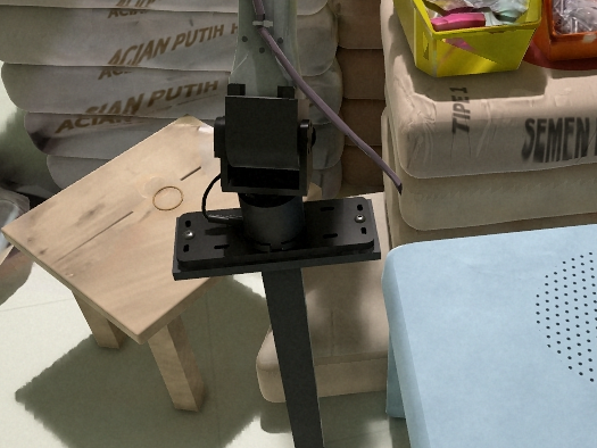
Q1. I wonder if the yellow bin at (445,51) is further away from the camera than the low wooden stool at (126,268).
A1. No.

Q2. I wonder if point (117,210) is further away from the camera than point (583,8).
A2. Yes.

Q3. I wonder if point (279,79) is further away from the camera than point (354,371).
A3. No.

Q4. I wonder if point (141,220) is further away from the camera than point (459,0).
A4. Yes.

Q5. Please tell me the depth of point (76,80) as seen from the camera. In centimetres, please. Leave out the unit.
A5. 133.5

